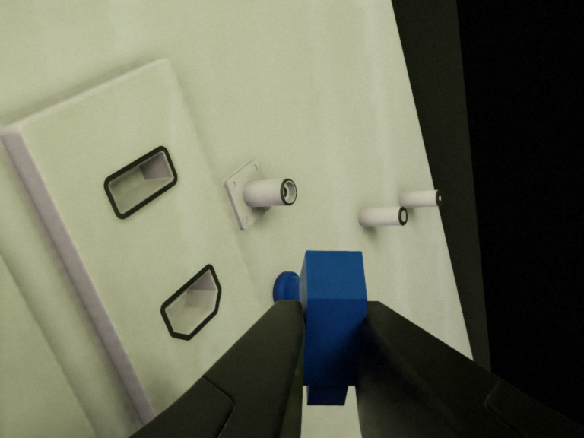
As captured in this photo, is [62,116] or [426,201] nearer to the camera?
[62,116]

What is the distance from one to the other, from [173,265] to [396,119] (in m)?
0.16

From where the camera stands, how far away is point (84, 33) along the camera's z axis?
15.6cm

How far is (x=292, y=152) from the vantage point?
227 millimetres

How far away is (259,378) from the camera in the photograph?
7.4 cm

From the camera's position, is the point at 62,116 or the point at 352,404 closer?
the point at 62,116

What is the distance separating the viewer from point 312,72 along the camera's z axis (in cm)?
23.9

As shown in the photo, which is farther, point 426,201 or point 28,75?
point 426,201

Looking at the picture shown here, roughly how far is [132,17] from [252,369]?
0.12 metres

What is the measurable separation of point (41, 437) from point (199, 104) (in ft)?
0.33

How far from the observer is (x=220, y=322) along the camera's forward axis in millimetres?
181

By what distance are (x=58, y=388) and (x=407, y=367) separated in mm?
90

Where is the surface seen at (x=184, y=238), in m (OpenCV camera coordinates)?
(-0.029, 0.005, 0.170)

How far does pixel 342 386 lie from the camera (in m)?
0.11

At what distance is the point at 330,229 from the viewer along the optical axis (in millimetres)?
247

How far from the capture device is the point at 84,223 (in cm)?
14.4

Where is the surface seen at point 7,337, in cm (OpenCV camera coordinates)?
(-5.7, 2.4, 12.8)

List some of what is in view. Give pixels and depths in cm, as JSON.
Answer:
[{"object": "small blue block", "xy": [327, 337], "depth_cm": 9.9}]
